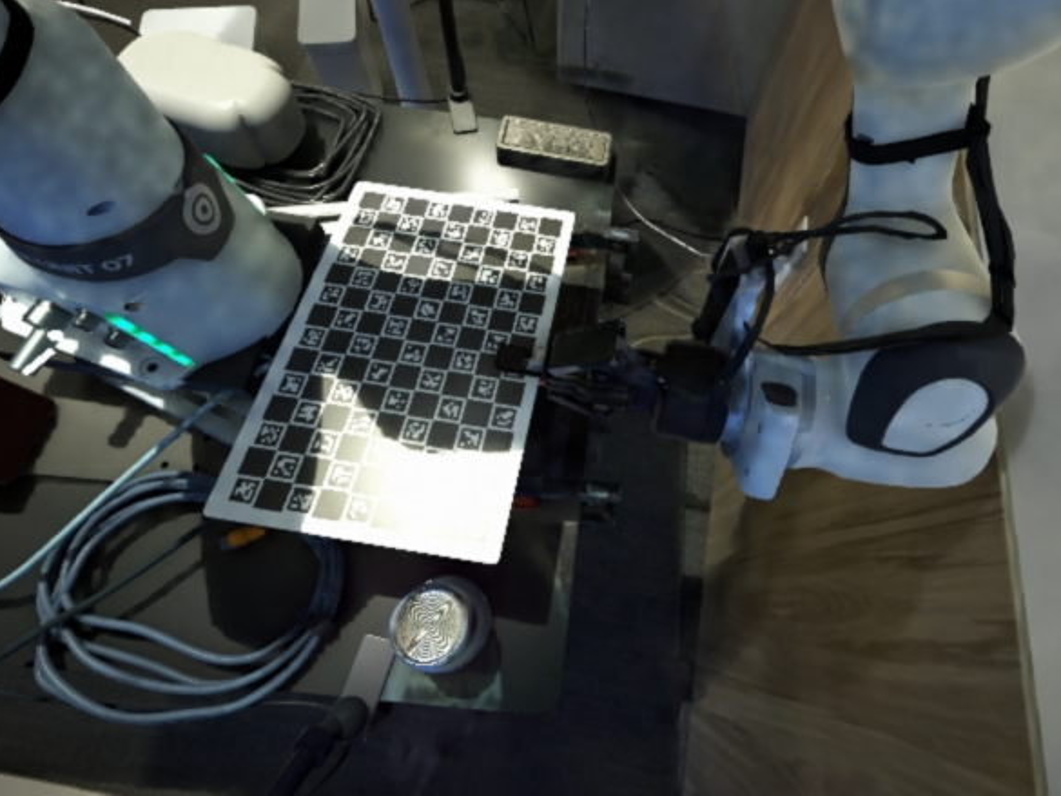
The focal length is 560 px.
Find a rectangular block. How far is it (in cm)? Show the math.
Location: (554, 151)
Opposite edges: (497, 139), (608, 159)
Span in the image = sqrt((608 - 497)^2 + (159 - 139)^2) = 113 px
True span: about 12.6 cm
Depth = focal length * true span / span in the image = 560 * 12.6 / 113 = 62.4 cm
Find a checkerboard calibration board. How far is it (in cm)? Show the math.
Location: (363, 423)
Opposite edges: (283, 341), (534, 396)
Span in the image = sqrt((534 - 283)^2 + (396 - 341)^2) = 257 px
True span: about 19.9 cm
Depth = focal length * true span / span in the image = 560 * 19.9 / 257 = 43.4 cm
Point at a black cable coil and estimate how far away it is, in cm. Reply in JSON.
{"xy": [343, 135], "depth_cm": 62.6}
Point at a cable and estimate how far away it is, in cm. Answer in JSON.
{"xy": [218, 399], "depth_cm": 43.9}
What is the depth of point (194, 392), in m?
0.465
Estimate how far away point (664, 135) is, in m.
1.731
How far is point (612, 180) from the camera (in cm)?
64.4
